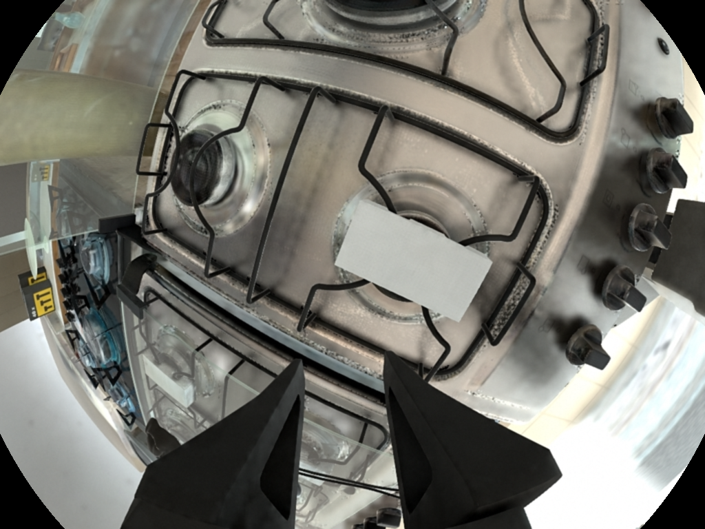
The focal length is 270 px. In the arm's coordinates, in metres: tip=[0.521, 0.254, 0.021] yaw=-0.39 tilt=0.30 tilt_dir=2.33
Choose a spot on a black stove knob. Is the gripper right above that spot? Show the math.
Black stove knob: at (650, 231)
Going straight down, the gripper lands at: (378, 289)
Error right in the image ≈ 0.228 m
Error up in the image ≈ 0.059 m
Image right, in the arm's axes = (cos(yaw), sin(yaw)) = (cos(-0.39), sin(-0.39)) = (0.925, -0.380)
Image up, in the arm's axes = (-sin(yaw), cos(yaw)) = (0.380, 0.925)
Move = error right × image right + error up × image up = 0.228 × (0.925, -0.380) + 0.059 × (0.380, 0.925) = (0.233, -0.032) m
New position = tip + move = (0.521, 0.254) + (0.233, -0.032) = (0.754, 0.222) m
Length of the move = √(0.233² + (-0.032)²) = 0.235 m
Lined up (within 0.02 m)? 0.235 ≥ 0.02, so no
